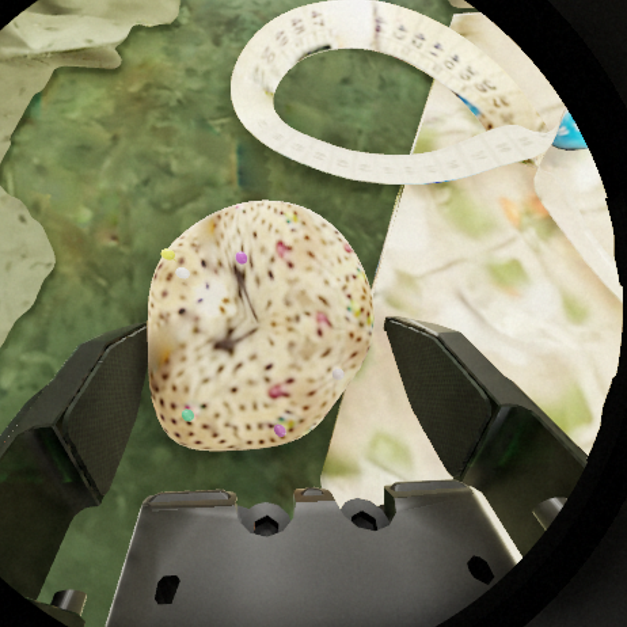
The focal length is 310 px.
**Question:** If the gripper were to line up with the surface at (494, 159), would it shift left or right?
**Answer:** Right.

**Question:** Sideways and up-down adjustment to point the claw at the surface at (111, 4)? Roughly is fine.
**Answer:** 7 centimeters to the left, 11 centimeters up.

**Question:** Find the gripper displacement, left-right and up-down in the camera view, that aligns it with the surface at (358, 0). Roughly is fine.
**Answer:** 5 centimeters to the right, 11 centimeters up.

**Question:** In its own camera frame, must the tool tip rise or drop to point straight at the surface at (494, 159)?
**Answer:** Up.

